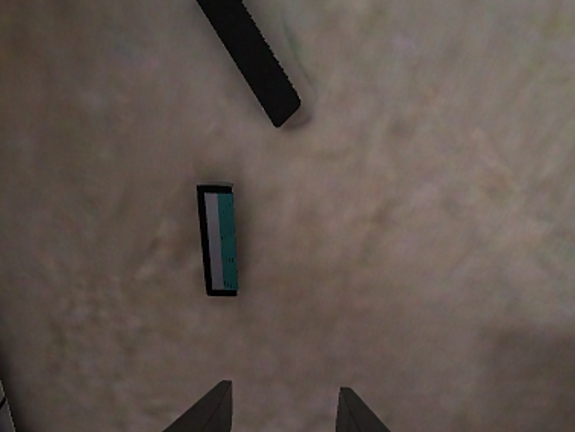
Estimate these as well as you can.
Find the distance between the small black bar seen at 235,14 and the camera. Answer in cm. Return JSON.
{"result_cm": 11}

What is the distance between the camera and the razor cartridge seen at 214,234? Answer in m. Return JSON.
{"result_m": 0.13}

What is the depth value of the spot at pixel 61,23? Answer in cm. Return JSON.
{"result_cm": 11}

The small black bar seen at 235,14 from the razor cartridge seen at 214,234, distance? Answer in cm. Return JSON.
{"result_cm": 6}

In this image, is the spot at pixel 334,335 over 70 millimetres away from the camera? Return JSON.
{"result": true}

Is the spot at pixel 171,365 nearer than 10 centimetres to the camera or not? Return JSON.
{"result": false}

